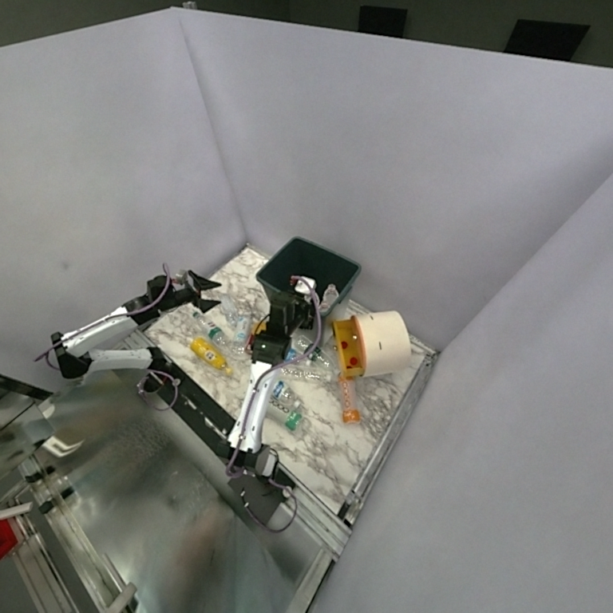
the yellow plastic bottle @ (203, 347) further from lens than the point at (447, 191)
(Y/N)
Y.
Which one is more in the foreground, the point at (599, 485) or the clear plastic bottle without label @ (303, 373)?
The point at (599, 485).
Depth to the point at (59, 448), please.
Roughly 971 millimeters.
How far is the point at (496, 77) away from the clear plastic bottle without label @ (303, 373)?
Roughly 958 millimeters.
From where this photo was taken, how far away is the point at (496, 77)?
Roughly 479 millimeters.
How far away from the viewer does the point at (56, 496) sit?
Roughly 899 millimeters.
